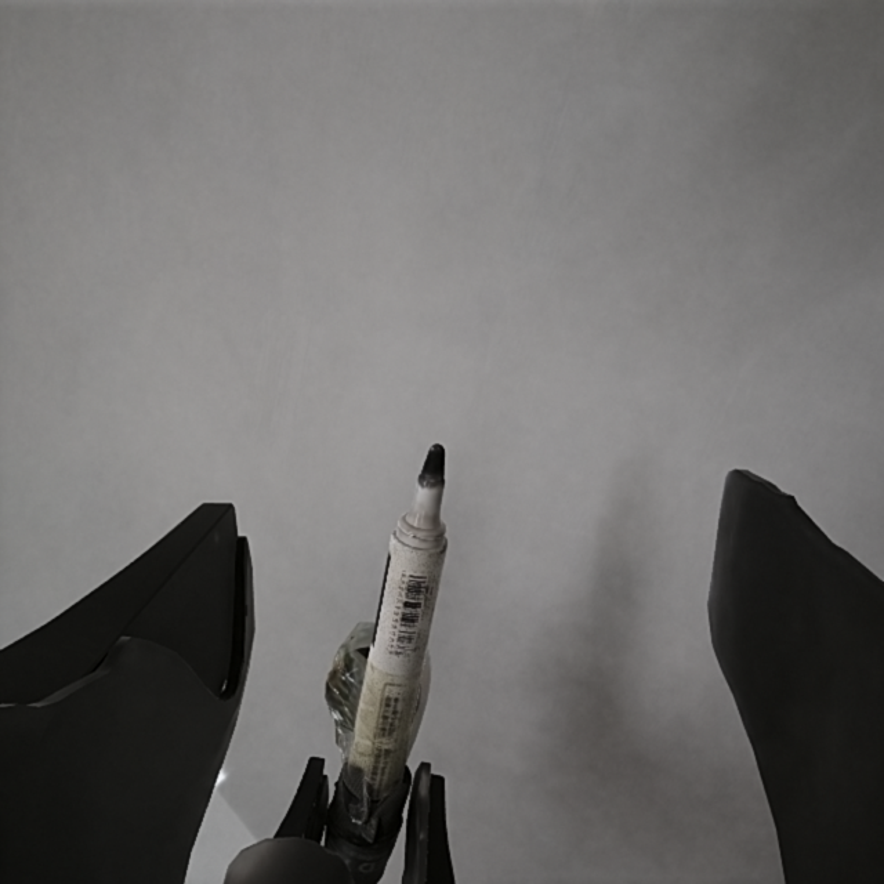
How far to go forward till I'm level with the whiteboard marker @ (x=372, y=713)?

6.7 centimeters

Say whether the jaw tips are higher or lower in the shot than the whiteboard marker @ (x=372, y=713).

higher

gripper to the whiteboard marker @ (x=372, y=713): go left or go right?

left

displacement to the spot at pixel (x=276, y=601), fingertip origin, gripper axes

left by 7.5 centimeters, then down by 14.4 centimeters, then forward by 16.6 centimeters

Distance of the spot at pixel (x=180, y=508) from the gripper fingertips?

23.0 centimeters

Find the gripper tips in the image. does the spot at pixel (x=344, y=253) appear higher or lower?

higher

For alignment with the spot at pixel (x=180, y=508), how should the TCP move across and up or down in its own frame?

left by 11.0 centimeters, then down by 10.5 centimeters

